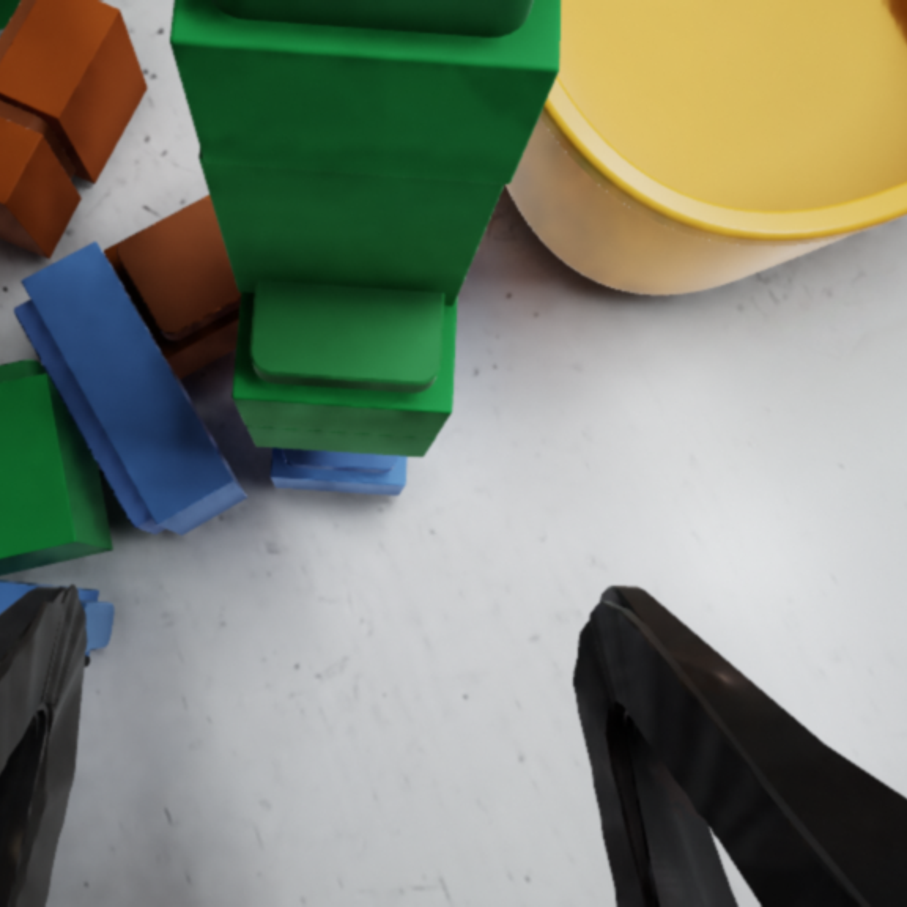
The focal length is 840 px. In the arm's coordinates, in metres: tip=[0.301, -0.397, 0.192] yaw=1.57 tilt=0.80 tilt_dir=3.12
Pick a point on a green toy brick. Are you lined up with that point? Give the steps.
Green toy brick: pixel (386, 377)
Going straight down, the gripper lands at: (330, 611)
Offset right in the image ≈ 0.008 m
Offset up in the image ≈ 0.033 m
Image right, in the arm's axes = (cos(yaw), sin(yaw)) = (cos(1.57), sin(1.57)) = (0.001, 1.000)
Image up, in the arm's axes = (-sin(yaw), cos(yaw)) = (-1.000, 0.001)
Move = offset right × image right + offset up × image up = 0.008 × (0.001, 1.000) + 0.033 × (-1.000, 0.001) = (-0.033, 0.008) m
Goal = tip + move = (0.301, -0.397) + (-0.033, 0.008) = (0.268, -0.389) m
Length of the move = √((-0.033)² + 0.008²) = 0.034 m
Lined up (within 0.02 m)? 0.034 ≥ 0.02, so no
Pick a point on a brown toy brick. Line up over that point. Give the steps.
Brown toy brick: pixel (2, 142)
Going straight down, the gripper lands at: (330, 611)
Offset right in the image ≈ -0.076 m
Offset up in the image ≈ 0.107 m
Image right, in the arm's axes = (cos(yaw), sin(yaw)) = (cos(1.57), sin(1.57)) = (0.001, 1.000)
Image up, in the arm's axes = (-sin(yaw), cos(yaw)) = (-1.000, 0.001)
Move = offset right × image right + offset up × image up = -0.076 × (0.001, 1.000) + 0.107 × (-1.000, 0.001) = (-0.107, -0.076) m
Goal = tip + move = (0.301, -0.397) + (-0.107, -0.076) = (0.194, -0.473) m
Length of the move = √((-0.107)² + (-0.076)²) = 0.131 m
Already lined up (within 0.02 m)? 0.131 ≥ 0.02, so no
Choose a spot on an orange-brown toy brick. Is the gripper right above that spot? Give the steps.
Orange-brown toy brick: pixel (74, 93)
Going straight down, the gripper lands at: (330, 611)
Offset right in the image ≈ -0.060 m
Offset up in the image ≈ 0.120 m
Image right, in the arm's axes = (cos(yaw), sin(yaw)) = (cos(1.57), sin(1.57)) = (0.001, 1.000)
Image up, in the arm's axes = (-sin(yaw), cos(yaw)) = (-1.000, 0.001)
Move = offset right × image right + offset up × image up = -0.060 × (0.001, 1.000) + 0.120 × (-1.000, 0.001) = (-0.120, -0.060) m
Goal = tip + move = (0.301, -0.397) + (-0.120, -0.060) = (0.181, -0.457) m
Length of the move = √((-0.120)² + (-0.060)²) = 0.134 m
Lined up (within 0.02 m)? 0.134 ≥ 0.02, so no
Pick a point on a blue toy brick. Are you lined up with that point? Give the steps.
Blue toy brick: pixel (125, 402)
Going straight down, the gripper lands at: (330, 611)
Offset right in the image ≈ -0.045 m
Offset up in the image ≈ 0.045 m
Image right, in the arm's axes = (cos(yaw), sin(yaw)) = (cos(1.57), sin(1.57)) = (0.001, 1.000)
Image up, in the arm's axes = (-sin(yaw), cos(yaw)) = (-1.000, 0.001)
Move = offset right × image right + offset up × image up = -0.045 × (0.001, 1.000) + 0.045 × (-1.000, 0.001) = (-0.045, -0.045) m
Goal = tip + move = (0.301, -0.397) + (-0.045, -0.045) = (0.256, -0.442) m
Length of the move = √((-0.045)² + (-0.045)²) = 0.064 m
Lined up (within 0.02 m)? 0.064 ≥ 0.02, so no
